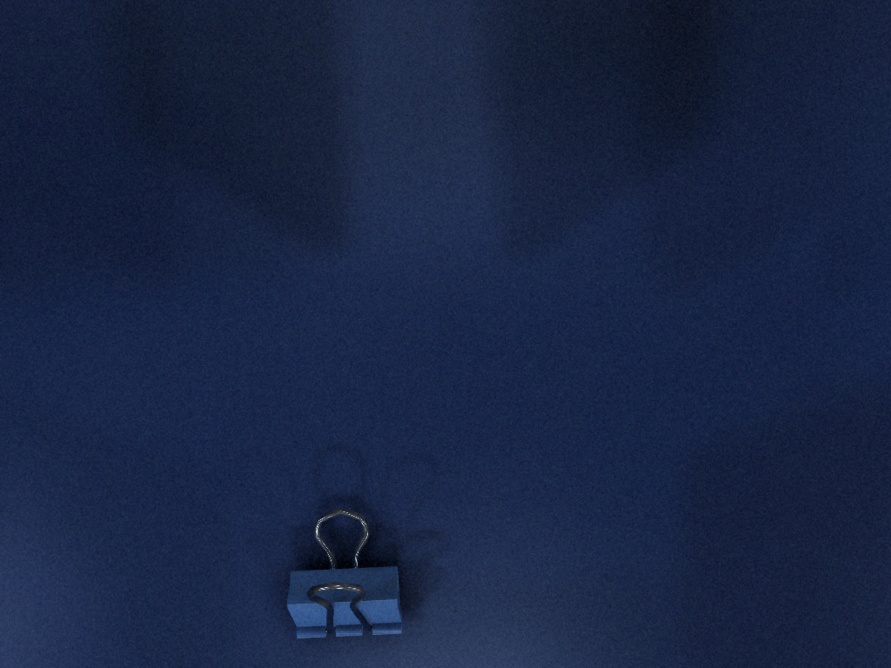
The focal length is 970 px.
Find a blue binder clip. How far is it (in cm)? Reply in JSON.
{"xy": [307, 603], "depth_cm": 12.8}
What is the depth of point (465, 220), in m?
0.120
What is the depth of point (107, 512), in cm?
13.2
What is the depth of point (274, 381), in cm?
12.6
